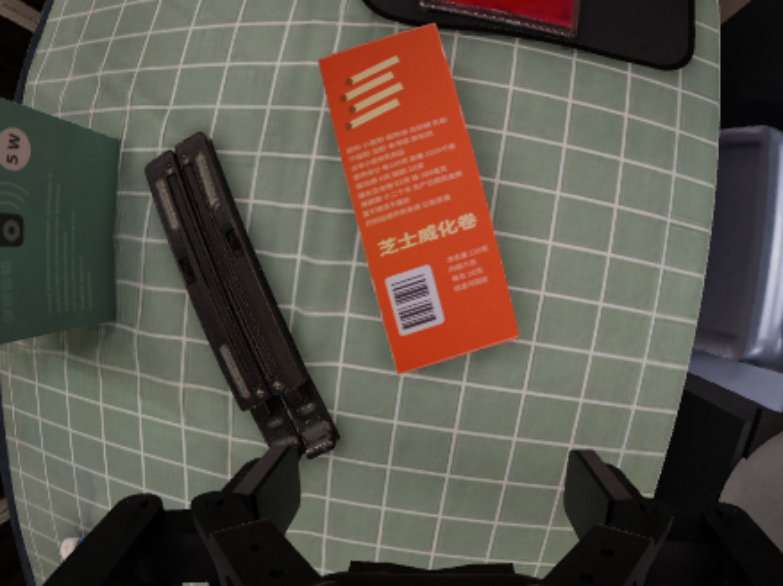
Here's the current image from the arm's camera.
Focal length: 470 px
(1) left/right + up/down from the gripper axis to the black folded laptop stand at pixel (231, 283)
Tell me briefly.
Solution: Roughly 151 millimeters left and 55 millimeters up.
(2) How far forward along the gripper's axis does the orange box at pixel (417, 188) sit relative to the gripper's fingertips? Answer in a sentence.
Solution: The orange box at pixel (417, 188) is 158 millimeters ahead.
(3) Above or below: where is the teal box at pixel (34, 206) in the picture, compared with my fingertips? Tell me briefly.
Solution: The teal box at pixel (34, 206) appears above the fingertips in the picture.
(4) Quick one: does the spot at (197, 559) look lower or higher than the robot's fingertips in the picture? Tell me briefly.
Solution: In the picture, the spot at (197, 559) appears lower than the robot's fingertips.
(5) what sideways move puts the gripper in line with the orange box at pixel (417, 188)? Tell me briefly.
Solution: 10 millimeters left, more or less.
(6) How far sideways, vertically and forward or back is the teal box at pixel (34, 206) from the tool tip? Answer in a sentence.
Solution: That's 278 millimeters left, 120 millimeters up and 109 millimeters forward.
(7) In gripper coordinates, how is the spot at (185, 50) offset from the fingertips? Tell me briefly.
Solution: Estimate: 215 millimeters left, 261 millimeters up and 211 millimeters forward.
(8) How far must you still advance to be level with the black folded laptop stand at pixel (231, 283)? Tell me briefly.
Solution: About 192 millimeters.
